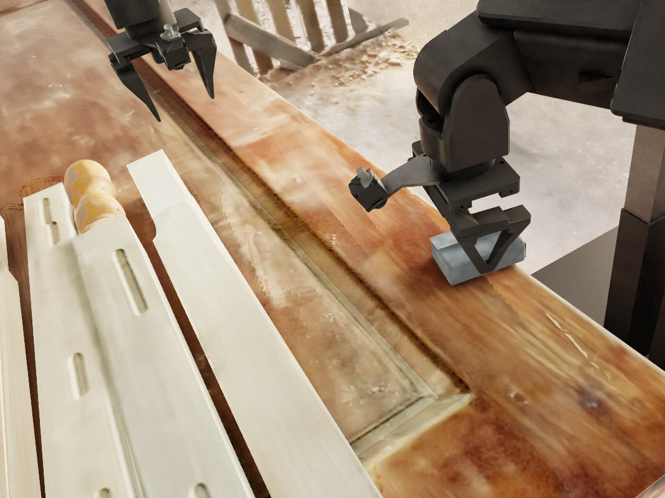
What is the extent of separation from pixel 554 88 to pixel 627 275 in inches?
23.54

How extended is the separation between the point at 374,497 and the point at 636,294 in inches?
28.13

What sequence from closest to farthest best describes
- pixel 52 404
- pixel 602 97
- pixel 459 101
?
pixel 602 97, pixel 459 101, pixel 52 404

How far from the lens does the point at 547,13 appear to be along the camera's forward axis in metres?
0.415

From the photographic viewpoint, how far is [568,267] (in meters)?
1.287

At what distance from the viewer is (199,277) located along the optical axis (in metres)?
0.611

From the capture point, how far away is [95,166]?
861 mm

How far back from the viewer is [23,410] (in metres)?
0.590

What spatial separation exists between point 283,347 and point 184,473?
0.421 feet

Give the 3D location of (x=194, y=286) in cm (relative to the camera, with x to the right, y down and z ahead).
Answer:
(-13.9, 3.7, 60.3)

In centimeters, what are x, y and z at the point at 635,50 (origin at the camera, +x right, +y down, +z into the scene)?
(17.2, -11.3, 34.3)

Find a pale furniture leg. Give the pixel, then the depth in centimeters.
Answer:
(191, 447), 46.0 centimeters

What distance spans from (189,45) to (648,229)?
66.9cm

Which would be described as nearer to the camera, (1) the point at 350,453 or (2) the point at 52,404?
(1) the point at 350,453

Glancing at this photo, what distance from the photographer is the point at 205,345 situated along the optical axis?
0.539 m

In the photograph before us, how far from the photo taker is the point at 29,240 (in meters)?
0.740

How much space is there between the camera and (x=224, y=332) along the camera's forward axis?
1.790 ft

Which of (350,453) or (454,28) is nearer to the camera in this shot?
(350,453)
